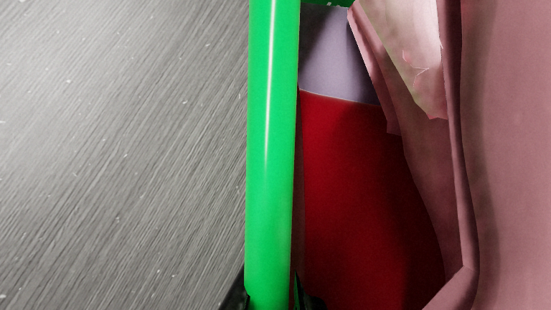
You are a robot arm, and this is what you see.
Question: Depth to point 486,276, please. Answer in a sentence.
Answer: I'd say 4.2 cm.

Question: From the camera's point of view, is point 408,95 more than 5 cm away?
Answer: yes

Question: Point 459,70 or point 153,280, farther from camera? Answer in a sentence.
Answer: It would be point 153,280.

Question: What is the true 3D distance from point 172,26 to point 222,97? Tell me briefly.
Answer: Best guess: 7.6 cm.

Question: Taking depth into account, what's the distance between point 153,280 and point 408,95? Tell me briefly.
Answer: Roughly 23.9 cm.

Question: Which of point 338,95 and point 172,26 is at the front, depth-wise? Answer in a sentence.
Answer: Point 338,95 is the nearer one.

Question: From this vantage point, how far off is point 222,97? Answer in a sentence.
Answer: The camera is 21.3 cm from point 222,97.

